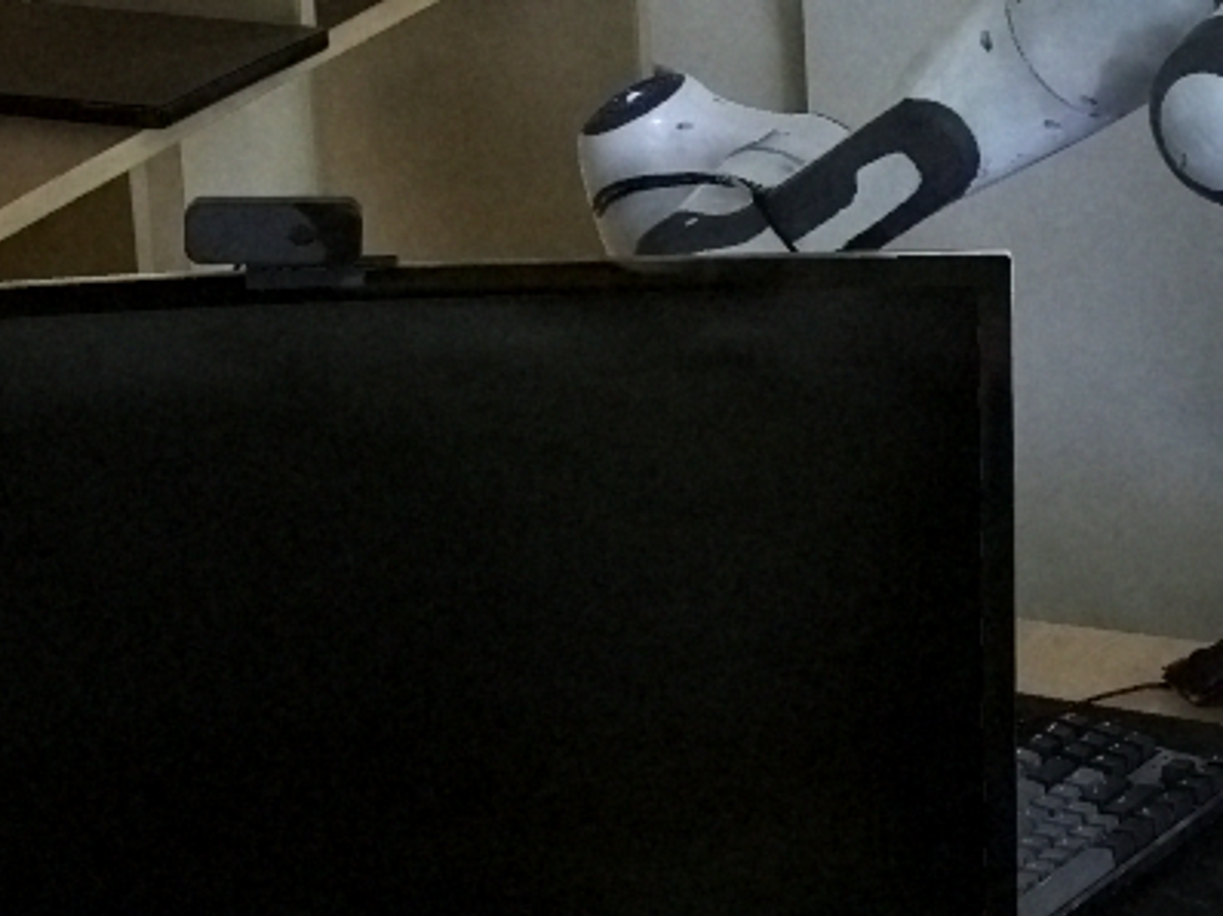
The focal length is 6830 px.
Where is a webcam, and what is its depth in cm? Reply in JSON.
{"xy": [271, 241], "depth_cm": 338.9}
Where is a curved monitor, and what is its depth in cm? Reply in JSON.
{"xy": [640, 816], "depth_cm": 346.0}
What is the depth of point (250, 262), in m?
3.394
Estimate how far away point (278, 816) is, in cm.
347.9
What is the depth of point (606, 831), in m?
3.465
